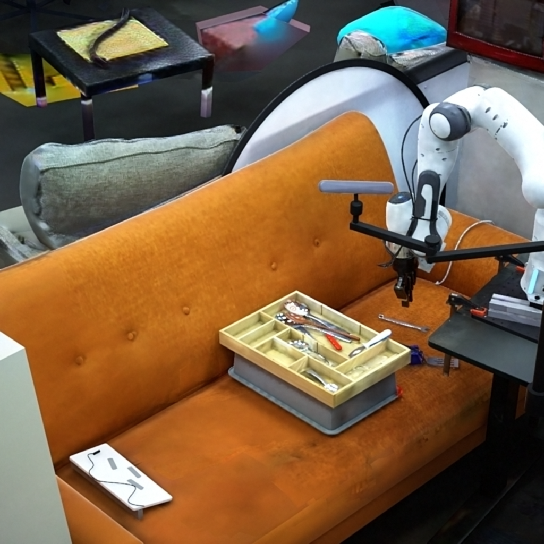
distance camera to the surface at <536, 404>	3.88 m
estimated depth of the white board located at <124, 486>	3.99 m
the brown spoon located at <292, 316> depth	4.46 m
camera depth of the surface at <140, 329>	4.26 m
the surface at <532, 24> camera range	4.56 m
